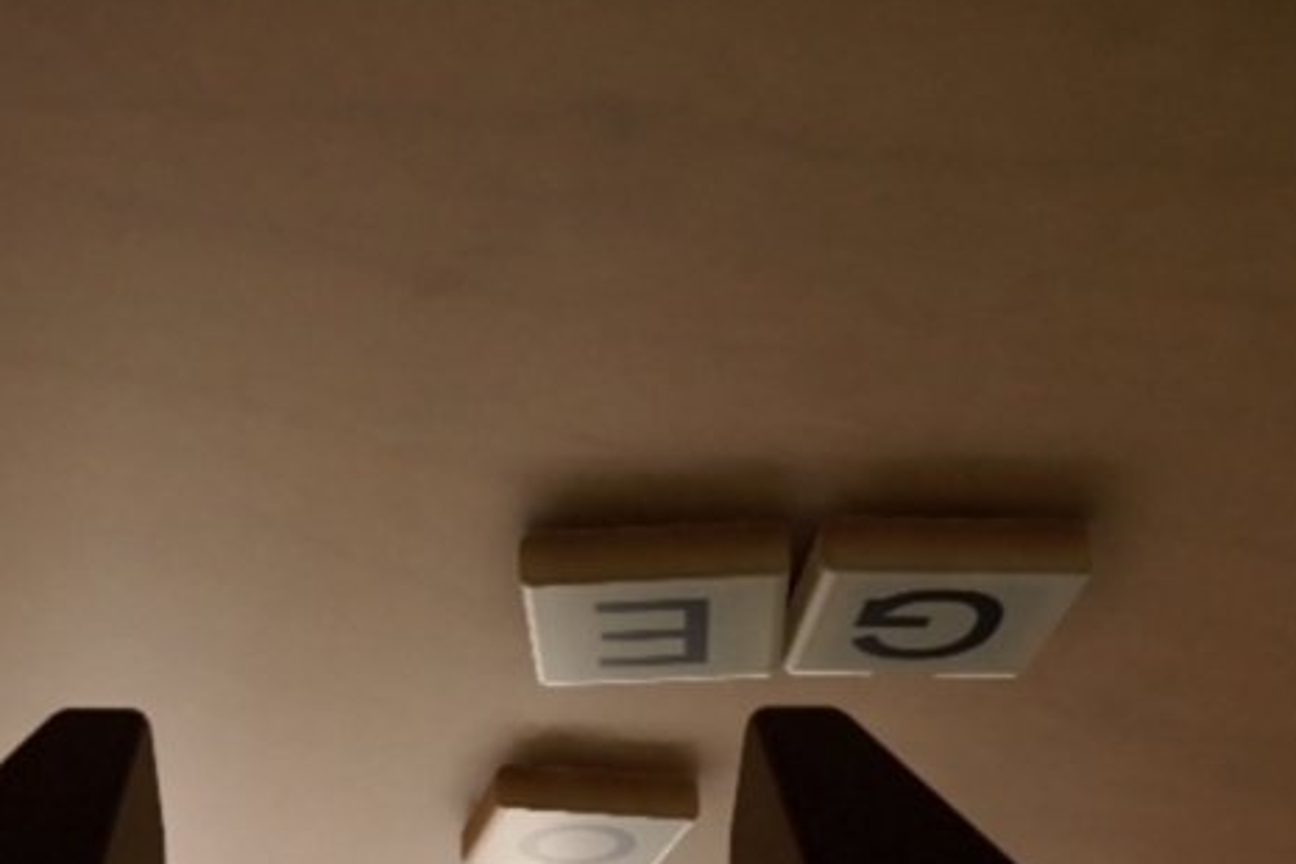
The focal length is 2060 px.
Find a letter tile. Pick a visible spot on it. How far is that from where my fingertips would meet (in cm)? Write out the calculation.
Where the fingertips would meet: at (448, 761), depth ≈ 9.3 cm
Letter tile: at (617, 812), depth ≈ 18.3 cm
Ahead = object depth − fingertip depth = 18.3 − 9.3 = 9.0 cm
Right of the fingertips ≈ 1.6 cm
Down from the fingertips ≈ 1.1 cm
Total distance = √(ahead² + right² + down²) = √(9.0² + 1.6² + 1.1²) = 9.2 cm
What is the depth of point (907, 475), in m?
0.14
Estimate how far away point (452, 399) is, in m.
0.13
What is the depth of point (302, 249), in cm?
11.4
